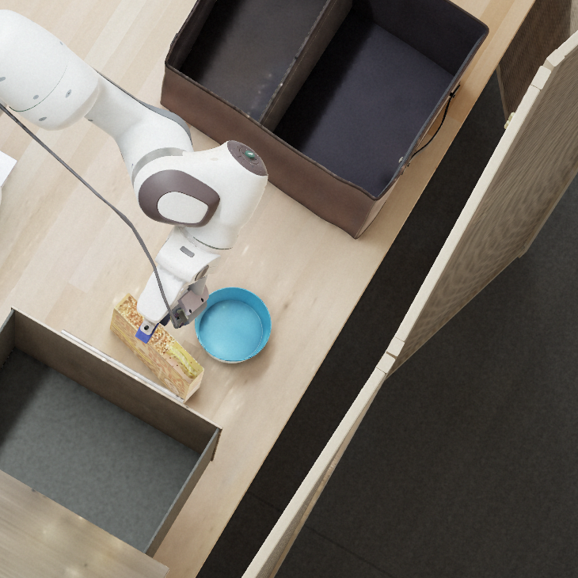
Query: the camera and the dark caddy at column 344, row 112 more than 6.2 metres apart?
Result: No
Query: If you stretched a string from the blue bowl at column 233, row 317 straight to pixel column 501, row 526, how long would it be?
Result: About 0.97 metres
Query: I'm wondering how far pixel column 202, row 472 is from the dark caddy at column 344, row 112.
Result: About 0.73 metres
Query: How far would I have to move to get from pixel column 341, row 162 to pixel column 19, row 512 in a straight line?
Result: About 0.94 metres
